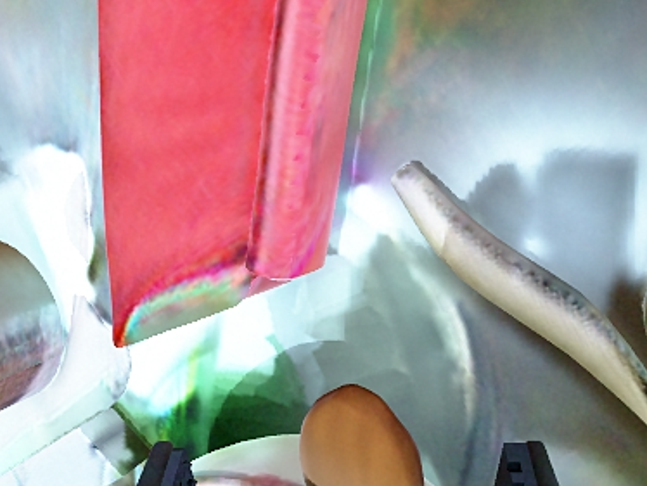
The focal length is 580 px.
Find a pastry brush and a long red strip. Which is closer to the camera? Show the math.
Pastry brush: at (357, 438), depth ≈ 7.9 cm
Long red strip: at (262, 83), depth ≈ 17.1 cm
Compare the depths: 7.9 < 17.1
Closer: pastry brush
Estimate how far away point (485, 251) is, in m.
0.183
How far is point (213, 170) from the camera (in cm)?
18.3
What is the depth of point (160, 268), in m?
0.194
